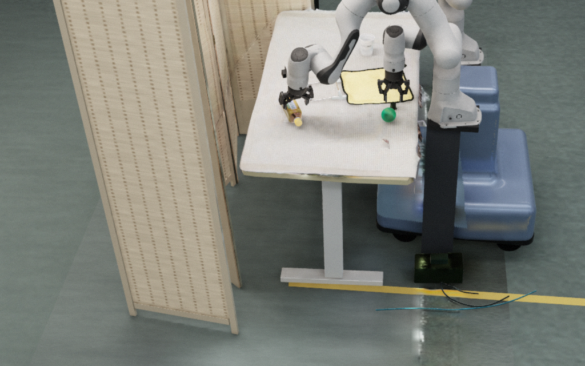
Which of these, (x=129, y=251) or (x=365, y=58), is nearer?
(x=129, y=251)

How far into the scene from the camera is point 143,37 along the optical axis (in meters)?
3.596

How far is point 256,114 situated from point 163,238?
2.221ft

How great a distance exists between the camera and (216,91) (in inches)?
192.49

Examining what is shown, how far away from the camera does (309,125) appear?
4320 mm

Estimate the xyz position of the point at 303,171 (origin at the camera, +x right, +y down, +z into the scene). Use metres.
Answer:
(0.042, -0.046, 4.057)

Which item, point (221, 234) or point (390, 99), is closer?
point (221, 234)

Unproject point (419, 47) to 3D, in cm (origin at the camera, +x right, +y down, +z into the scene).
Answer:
(52.4, -55.7, 423.8)

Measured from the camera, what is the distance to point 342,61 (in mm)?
4065

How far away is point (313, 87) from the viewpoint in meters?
4.563

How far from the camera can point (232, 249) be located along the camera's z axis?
4478mm

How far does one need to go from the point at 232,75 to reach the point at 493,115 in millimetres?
1542

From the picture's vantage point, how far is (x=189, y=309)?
438.6 centimetres

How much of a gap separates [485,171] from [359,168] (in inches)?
33.79

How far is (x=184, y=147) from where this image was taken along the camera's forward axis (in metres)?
3.845

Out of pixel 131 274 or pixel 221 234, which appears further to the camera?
pixel 131 274

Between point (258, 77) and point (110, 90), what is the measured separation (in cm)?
171.2
